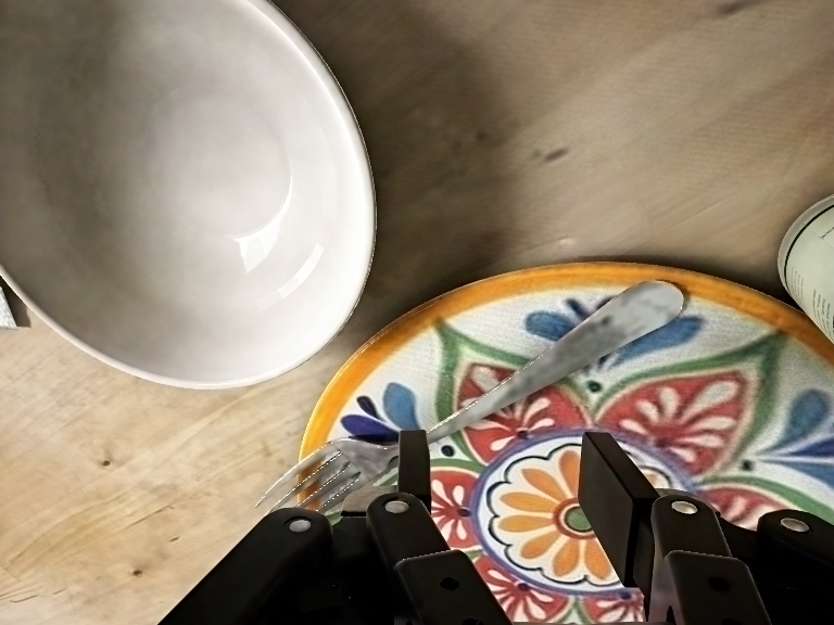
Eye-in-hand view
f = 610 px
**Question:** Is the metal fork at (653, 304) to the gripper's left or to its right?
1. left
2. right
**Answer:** 2.

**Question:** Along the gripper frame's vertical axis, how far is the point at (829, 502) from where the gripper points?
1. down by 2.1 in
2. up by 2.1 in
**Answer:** 1.

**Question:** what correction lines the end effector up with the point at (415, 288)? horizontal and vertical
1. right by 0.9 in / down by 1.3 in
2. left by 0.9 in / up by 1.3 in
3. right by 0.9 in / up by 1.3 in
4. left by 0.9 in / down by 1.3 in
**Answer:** 2.

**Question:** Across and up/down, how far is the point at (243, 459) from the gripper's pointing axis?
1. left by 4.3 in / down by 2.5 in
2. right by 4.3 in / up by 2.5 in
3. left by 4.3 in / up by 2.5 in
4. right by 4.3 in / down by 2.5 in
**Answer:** 1.

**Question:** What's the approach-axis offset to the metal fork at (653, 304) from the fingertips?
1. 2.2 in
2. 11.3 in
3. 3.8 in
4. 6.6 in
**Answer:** 1.

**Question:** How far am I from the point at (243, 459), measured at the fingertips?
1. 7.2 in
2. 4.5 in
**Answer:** 1.

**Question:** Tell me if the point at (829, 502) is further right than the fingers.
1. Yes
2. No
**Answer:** 1.

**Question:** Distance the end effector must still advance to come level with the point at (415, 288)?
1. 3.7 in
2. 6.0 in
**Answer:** 1.

